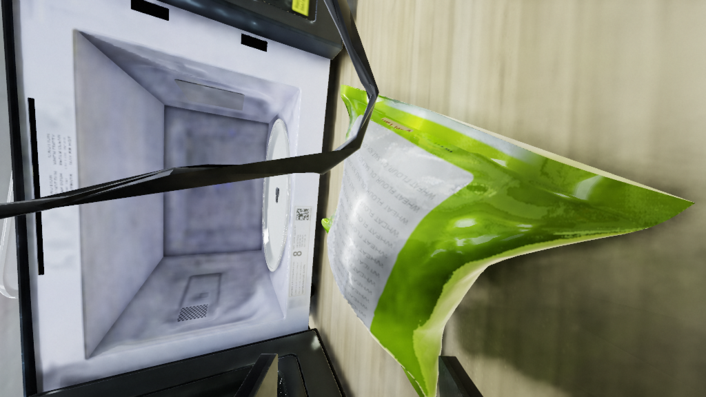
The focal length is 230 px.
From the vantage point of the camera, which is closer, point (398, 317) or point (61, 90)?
point (398, 317)

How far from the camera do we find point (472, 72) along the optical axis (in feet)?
0.402

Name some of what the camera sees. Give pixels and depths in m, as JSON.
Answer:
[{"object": "green noodle packet", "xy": [494, 187], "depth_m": 0.079}]

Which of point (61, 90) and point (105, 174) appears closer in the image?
point (61, 90)

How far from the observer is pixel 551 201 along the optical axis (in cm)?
6.8

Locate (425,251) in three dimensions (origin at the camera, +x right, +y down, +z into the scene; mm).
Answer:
(28, 21, 88)

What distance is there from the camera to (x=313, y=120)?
10.46 inches

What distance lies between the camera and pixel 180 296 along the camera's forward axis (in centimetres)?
32.9

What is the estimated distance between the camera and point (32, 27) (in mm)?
164

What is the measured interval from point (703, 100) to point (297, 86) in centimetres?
26.5

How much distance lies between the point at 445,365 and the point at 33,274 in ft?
1.003

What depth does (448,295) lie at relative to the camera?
9.5 centimetres

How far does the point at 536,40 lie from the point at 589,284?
3.89 inches

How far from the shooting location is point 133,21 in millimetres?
187

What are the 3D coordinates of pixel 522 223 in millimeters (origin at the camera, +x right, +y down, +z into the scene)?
(52, 8, 69)

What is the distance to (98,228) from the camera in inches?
8.47

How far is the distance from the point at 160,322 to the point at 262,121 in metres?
0.366

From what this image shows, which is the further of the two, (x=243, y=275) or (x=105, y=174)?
(x=243, y=275)
